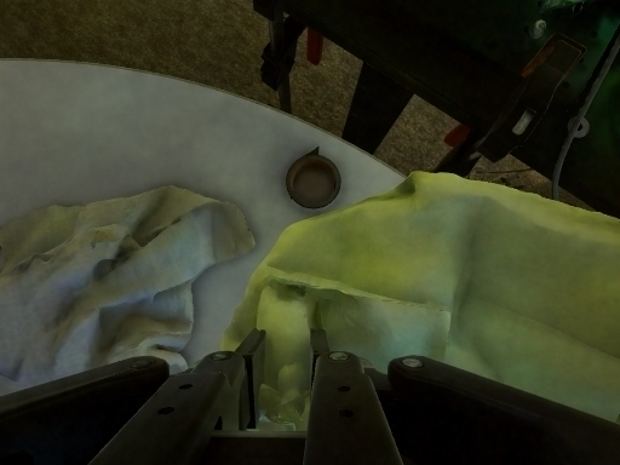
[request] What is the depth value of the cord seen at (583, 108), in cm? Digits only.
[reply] 26.0
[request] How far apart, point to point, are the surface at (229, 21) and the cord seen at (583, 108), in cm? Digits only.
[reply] 111.5
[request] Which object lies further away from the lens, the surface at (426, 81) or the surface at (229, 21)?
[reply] surface at (229, 21)
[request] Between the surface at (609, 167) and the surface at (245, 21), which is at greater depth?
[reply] surface at (245, 21)
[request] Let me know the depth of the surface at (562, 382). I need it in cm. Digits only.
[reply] 11.2
